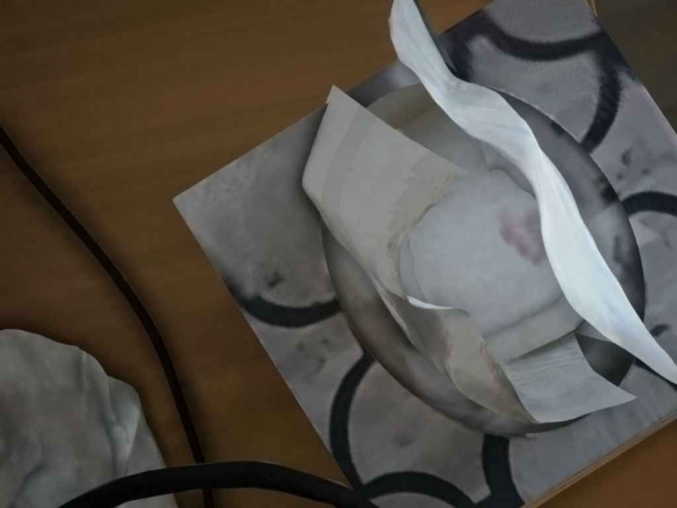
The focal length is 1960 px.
Q1. The tissue at column 532, row 358 is less than 100 centimeters from camera, true? Return a boolean.
A1. true

Q2. what depth is the spot at pixel column 668, row 488 at
Report lengths in centimetres.
A2. Approximately 59.2 centimeters.

Q3. How far from the camera would you say the spot at pixel column 3, row 161 is? Report lengths in centimetres.
A3. It's roughly 61.9 centimeters from the lens.

